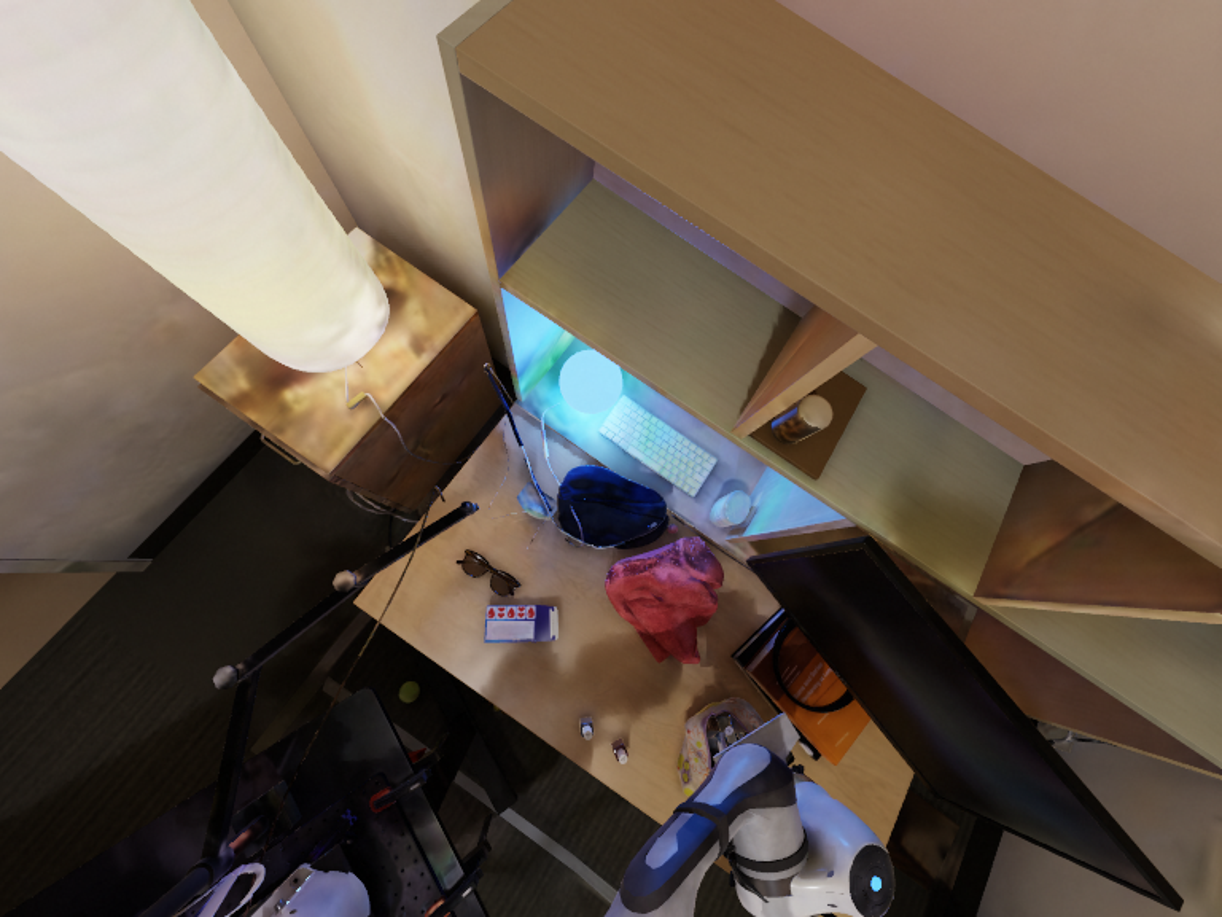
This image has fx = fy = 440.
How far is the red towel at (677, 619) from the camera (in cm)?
92.4
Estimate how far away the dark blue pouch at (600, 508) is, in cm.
102.4
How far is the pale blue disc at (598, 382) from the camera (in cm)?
97.2
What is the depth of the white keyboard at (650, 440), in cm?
104.8
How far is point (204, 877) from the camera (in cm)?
63.8
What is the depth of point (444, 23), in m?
0.630
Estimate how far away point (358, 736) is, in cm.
85.8
